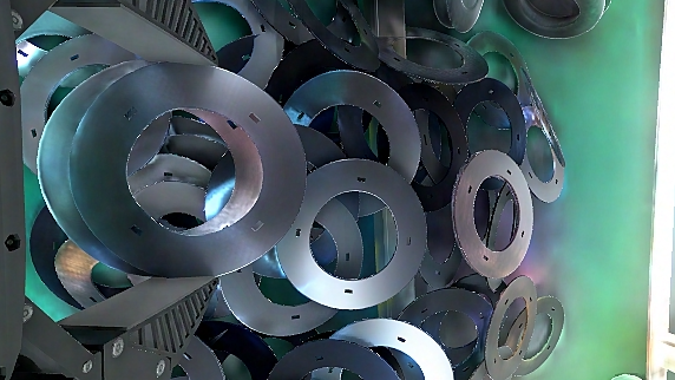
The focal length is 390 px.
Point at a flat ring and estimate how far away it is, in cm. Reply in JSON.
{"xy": [109, 197], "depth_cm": 16.5}
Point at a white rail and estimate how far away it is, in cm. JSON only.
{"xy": [667, 109], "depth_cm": 50.3}
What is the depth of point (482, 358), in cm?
33.4
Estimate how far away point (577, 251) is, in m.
0.462
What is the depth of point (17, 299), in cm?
6.7
